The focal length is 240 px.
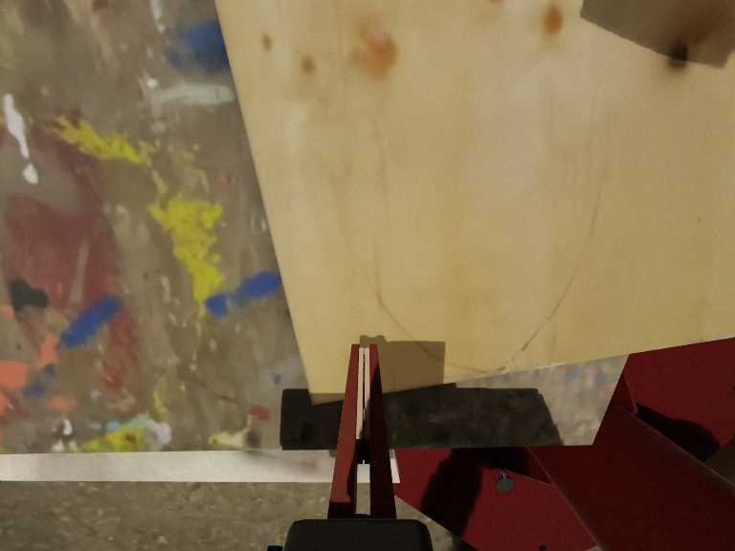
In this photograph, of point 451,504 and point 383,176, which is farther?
point 451,504

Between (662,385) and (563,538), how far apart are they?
0.320m

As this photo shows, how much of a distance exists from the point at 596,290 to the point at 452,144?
0.342 ft

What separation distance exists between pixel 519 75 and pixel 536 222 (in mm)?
65

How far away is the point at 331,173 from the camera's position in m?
0.112

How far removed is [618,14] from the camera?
101 mm

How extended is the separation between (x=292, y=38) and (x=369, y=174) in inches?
2.49

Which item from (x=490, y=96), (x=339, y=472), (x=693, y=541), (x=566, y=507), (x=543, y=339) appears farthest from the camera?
(x=566, y=507)

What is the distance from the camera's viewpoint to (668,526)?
188 mm

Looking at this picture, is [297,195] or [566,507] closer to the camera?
[297,195]

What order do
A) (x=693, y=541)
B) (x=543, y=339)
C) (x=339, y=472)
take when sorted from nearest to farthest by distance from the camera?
(x=339, y=472) → (x=543, y=339) → (x=693, y=541)

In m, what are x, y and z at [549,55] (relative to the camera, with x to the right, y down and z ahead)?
(0.078, -0.095, 0.104)

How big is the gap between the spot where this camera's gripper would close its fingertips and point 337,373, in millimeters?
22

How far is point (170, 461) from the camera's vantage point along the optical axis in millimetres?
188

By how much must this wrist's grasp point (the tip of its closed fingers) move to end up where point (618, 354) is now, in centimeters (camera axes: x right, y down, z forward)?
(13.7, 0.0, 1.1)

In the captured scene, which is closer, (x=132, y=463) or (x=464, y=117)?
(x=464, y=117)

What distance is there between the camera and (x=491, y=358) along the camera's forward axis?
130 mm

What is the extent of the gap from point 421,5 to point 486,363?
0.168 meters

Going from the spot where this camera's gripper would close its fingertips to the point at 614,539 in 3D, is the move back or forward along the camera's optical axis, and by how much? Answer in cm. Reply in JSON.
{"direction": "forward", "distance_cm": 9.3}

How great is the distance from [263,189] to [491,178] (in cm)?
10.7

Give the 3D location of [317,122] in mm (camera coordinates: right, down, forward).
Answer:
(-23, -68, 108)

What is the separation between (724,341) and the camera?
0.359 metres

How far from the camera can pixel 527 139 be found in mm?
110

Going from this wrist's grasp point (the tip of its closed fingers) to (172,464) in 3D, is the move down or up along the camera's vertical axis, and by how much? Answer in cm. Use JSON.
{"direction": "down", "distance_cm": 10.6}

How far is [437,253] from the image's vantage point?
0.392 feet

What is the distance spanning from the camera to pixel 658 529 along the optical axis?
7.51 inches

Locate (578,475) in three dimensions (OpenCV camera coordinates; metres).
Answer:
(0.220, 0.209, 0.252)
